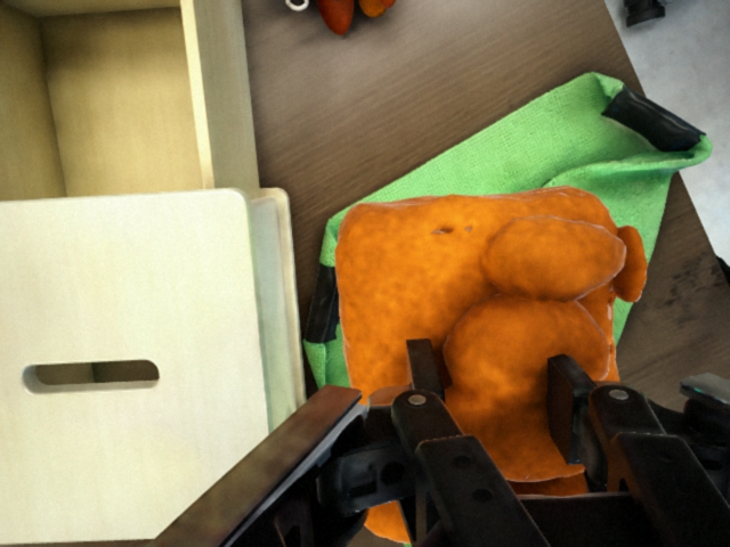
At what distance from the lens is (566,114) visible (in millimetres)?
298

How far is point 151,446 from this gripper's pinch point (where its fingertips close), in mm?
147

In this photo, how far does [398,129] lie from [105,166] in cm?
16.8

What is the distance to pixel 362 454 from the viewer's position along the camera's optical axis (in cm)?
11.3

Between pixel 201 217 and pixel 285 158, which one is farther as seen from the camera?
pixel 285 158

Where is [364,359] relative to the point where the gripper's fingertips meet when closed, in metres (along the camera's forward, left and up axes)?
(0.009, 0.036, 0.000)

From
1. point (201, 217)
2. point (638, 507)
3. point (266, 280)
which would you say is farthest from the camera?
point (266, 280)

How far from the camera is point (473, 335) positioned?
15.2 cm

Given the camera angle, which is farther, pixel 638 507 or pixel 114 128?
pixel 114 128

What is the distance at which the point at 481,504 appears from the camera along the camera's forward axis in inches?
3.17

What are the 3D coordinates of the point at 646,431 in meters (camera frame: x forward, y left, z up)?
(0.105, -0.056, -0.032)

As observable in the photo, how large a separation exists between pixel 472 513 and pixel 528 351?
0.244 ft

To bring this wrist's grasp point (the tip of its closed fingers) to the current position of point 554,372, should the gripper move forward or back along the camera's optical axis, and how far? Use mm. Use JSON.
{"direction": "back", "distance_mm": 27}

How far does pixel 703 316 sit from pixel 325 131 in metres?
0.256

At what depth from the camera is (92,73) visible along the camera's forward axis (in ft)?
0.935

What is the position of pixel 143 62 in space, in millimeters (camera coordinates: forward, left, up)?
(283, 120, 115)

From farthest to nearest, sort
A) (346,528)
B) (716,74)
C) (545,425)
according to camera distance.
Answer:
(716,74), (545,425), (346,528)

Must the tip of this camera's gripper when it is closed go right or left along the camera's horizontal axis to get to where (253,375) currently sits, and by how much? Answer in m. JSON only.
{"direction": "left", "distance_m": 0.082}

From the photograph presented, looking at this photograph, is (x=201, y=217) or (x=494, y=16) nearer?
(x=201, y=217)

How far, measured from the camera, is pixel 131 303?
21.1 cm

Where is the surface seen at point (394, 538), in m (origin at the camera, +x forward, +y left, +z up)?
(0.158, -0.009, -0.080)

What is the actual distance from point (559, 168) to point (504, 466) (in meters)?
0.205

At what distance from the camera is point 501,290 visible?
6.24 inches

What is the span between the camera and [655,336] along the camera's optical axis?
1.062 feet

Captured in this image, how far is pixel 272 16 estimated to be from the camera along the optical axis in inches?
11.50

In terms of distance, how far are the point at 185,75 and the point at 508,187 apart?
0.191 m

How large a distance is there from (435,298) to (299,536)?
0.089 meters
